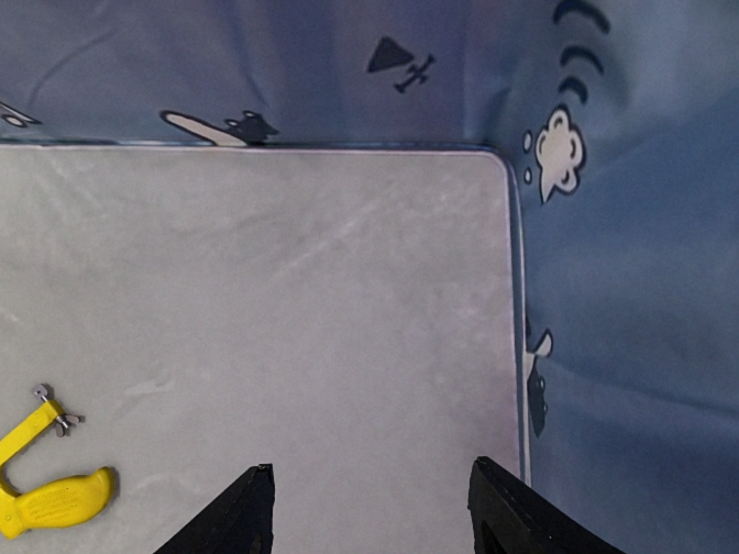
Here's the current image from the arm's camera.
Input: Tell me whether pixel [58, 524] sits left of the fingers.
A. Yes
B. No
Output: A. Yes
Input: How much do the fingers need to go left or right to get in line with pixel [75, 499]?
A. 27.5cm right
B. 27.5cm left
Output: B. 27.5cm left
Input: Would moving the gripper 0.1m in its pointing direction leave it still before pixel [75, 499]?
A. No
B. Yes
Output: B. Yes
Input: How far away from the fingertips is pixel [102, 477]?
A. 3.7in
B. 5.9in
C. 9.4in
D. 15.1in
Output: D. 15.1in
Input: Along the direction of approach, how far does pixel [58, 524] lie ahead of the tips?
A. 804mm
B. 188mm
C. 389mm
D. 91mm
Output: B. 188mm
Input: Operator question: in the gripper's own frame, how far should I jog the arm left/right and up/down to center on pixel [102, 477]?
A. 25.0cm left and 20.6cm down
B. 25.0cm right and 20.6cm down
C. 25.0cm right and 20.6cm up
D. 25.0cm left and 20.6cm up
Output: A. 25.0cm left and 20.6cm down
